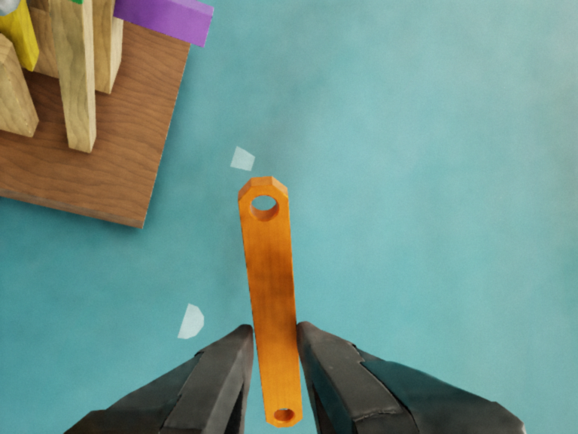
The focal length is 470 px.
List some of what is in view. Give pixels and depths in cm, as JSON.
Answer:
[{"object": "link", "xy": [275, 339], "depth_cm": 15.8}]

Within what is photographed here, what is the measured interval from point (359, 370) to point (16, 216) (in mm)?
186

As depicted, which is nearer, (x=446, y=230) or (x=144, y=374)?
(x=144, y=374)

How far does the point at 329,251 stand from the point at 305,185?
0.136 ft

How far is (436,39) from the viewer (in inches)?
14.34

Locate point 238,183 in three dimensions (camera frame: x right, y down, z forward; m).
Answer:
(-0.028, -0.019, 0.266)

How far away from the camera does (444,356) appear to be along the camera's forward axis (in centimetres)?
27.5

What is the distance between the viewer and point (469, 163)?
1.093 ft

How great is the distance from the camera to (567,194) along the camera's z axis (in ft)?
1.178

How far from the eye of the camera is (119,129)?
0.237 m

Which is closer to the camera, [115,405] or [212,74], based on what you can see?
[115,405]

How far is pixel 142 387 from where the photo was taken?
0.103 meters

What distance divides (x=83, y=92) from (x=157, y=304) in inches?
4.05

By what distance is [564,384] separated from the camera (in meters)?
0.299

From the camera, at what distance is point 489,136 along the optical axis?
13.77 inches

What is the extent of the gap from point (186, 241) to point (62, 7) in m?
0.128

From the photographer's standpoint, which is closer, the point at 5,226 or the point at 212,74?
the point at 5,226

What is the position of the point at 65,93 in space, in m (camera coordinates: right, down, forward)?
(-0.087, -0.048, 0.184)
